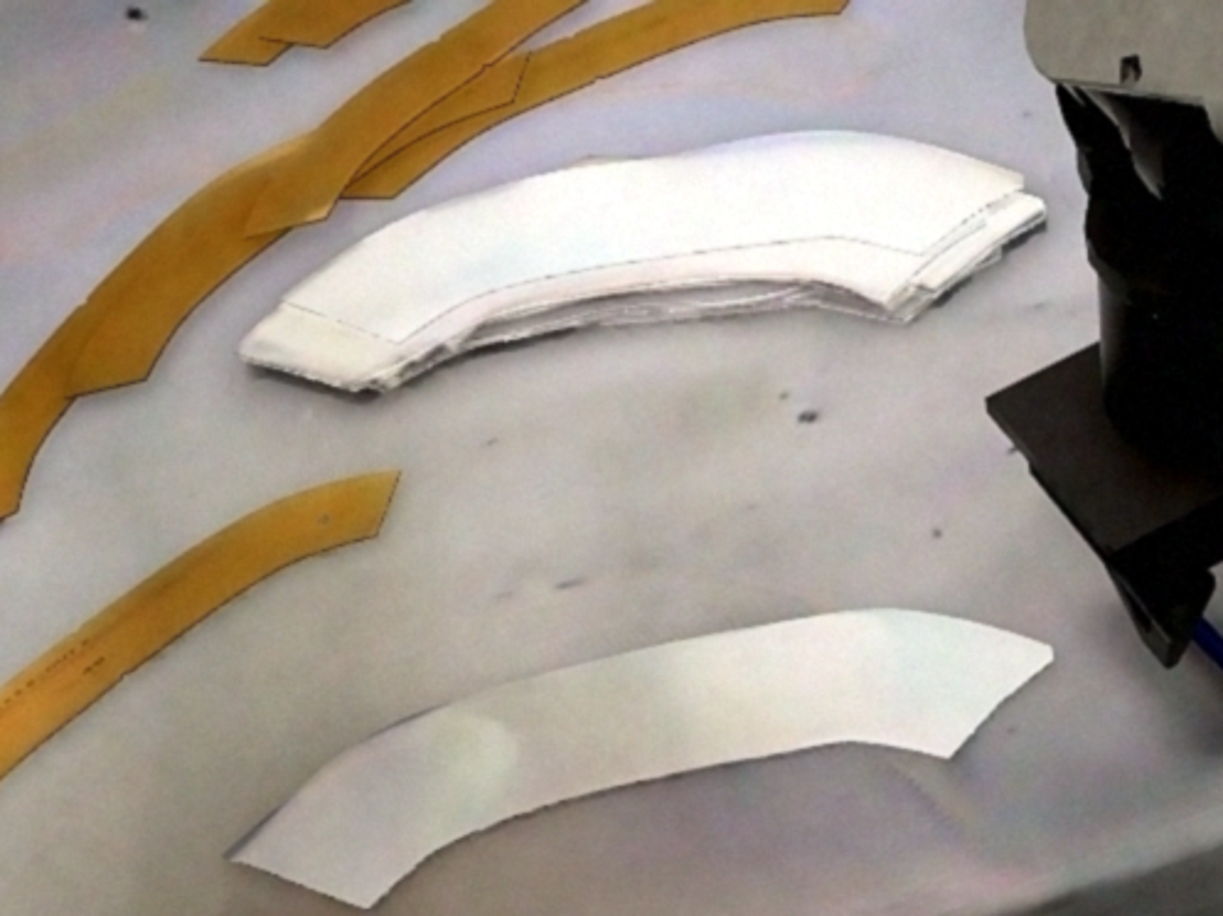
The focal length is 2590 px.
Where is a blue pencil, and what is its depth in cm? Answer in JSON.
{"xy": [1207, 636], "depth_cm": 78.7}
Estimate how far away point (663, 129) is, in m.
0.965
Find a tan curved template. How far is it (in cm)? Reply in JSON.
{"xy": [15, 732], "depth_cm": 83.3}
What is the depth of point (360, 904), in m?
0.777
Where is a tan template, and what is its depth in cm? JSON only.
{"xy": [153, 296], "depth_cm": 94.1}
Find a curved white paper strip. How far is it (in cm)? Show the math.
Position in the image: (768, 690)
Endpoints: (226, 851), (1038, 641)
Size in pixels = √((1038 − 226)² + (851 − 641)²) = 839 px
Physical size ≈ 25.8 cm
Depth = focal length × physical size / size in pixels = 2590 × 25.8 / 839 = 79.6 cm
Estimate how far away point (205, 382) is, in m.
0.918
